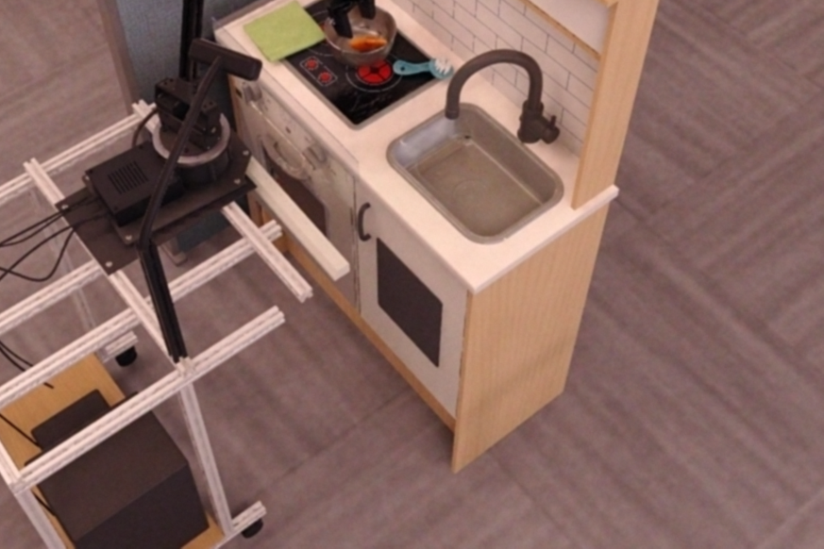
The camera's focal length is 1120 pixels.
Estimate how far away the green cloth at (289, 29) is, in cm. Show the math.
Real span ≈ 11.0 cm
Edge pixels: (256, 46), (312, 18)
Span in pixels = √((312 - 256)² + (46 - 18)²) = 63 px
Distance from the camera = focal length · real span / span in pixels = 1120 · 11.0 / 63 = 195.6 cm
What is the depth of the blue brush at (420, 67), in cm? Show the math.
Real span ≈ 9.8 cm
Edge pixels: (392, 67), (453, 67)
Span in pixels = 453 - 392 = 61 px
Distance from the camera = focal length · real span / span in pixels = 1120 · 9.8 / 61 = 179.9 cm
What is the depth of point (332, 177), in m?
1.812
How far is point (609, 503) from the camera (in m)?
2.020
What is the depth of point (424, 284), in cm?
171.9
